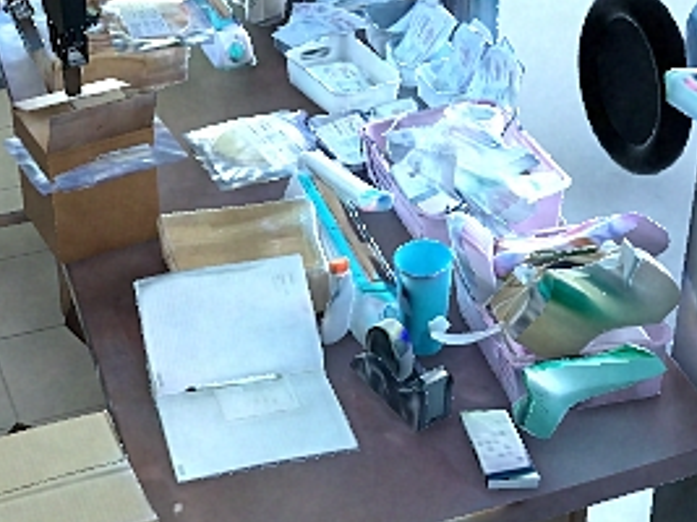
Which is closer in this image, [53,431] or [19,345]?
[53,431]

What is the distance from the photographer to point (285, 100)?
3076 millimetres

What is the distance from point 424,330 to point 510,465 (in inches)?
10.61

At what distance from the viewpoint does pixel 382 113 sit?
300.3 cm

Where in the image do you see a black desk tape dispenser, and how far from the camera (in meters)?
(413,392), 2.304 meters

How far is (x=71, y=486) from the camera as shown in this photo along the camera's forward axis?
205.5cm

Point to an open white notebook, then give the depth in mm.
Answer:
(233, 309), 2440 mm

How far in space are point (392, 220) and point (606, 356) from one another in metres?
0.592

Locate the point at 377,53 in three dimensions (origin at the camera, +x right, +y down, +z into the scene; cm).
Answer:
(5.3, -38.6, 322.1)

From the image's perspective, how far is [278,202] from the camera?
2676 millimetres

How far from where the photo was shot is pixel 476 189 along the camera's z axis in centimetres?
254.7

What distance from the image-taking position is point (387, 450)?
90.38 inches

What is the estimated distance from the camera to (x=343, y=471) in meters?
2.261

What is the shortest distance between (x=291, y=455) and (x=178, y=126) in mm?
898

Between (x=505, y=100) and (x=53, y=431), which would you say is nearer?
(x=53, y=431)

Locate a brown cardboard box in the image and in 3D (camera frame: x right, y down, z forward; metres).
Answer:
(92, 123), at (-0.377, -0.202, 2.528)

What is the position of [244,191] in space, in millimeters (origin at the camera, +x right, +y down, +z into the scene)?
(-171, -113, 2824)

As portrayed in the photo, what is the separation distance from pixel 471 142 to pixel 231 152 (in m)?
0.466

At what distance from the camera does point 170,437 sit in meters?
2.312

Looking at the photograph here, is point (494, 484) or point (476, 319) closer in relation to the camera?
point (494, 484)
